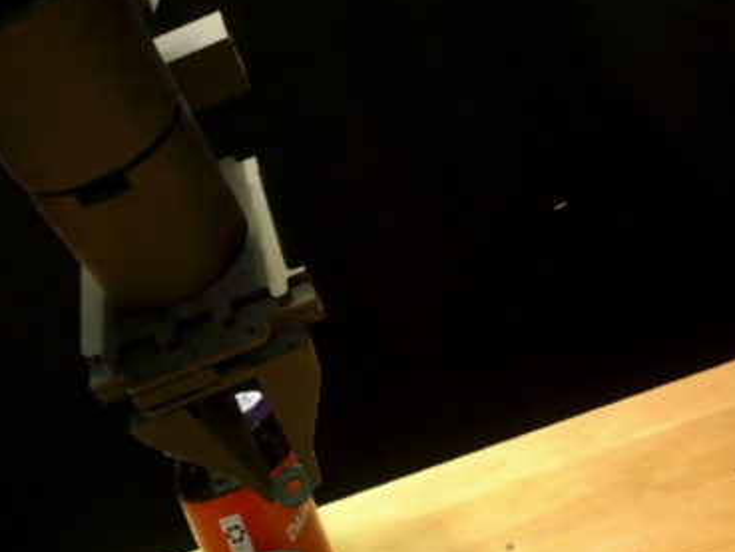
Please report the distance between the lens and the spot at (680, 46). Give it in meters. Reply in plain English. Seen from the camera, the spot at (680, 46) lies at a depth of 0.792m.
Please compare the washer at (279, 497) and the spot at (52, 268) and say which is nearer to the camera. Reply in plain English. Out of the washer at (279, 497) and the spot at (52, 268), closest to the camera is the washer at (279, 497).
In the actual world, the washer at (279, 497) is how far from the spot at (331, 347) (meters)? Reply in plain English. The Euclidean distance from the washer at (279, 497) to the spot at (331, 347) measures 0.591m.
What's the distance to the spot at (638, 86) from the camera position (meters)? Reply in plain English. The spot at (638, 86) sits 0.815m from the camera.
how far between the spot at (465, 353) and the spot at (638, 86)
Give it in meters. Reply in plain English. The vector from the spot at (465, 353) to the spot at (638, 86) has a length of 0.342m.
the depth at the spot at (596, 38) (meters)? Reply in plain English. Looking through the camera, the spot at (596, 38) is about 0.814m away.
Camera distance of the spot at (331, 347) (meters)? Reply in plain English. The spot at (331, 347) lies at roughly 0.891m from the camera.
